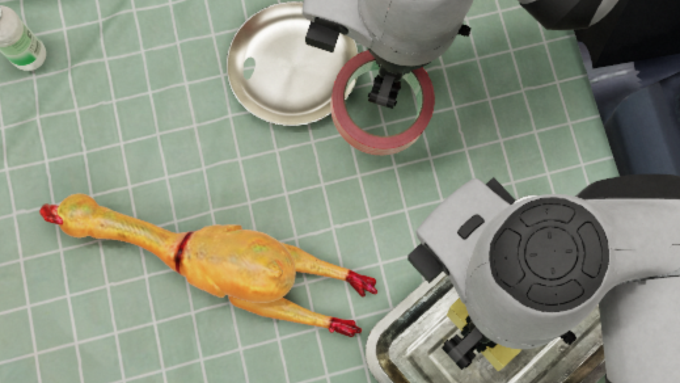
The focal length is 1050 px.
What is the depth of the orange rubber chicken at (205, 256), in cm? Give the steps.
Physical size ≈ 6.4 cm
Edge pixels: (194, 285), (219, 224)
Apparent size = √((219 − 194)² + (285 − 224)²) = 66 px
Depth = focal length × physical size / apparent size = 1050 × 6.4 / 66 = 101.8 cm
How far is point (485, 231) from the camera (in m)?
0.659
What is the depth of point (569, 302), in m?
0.617
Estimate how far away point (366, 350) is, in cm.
103.3
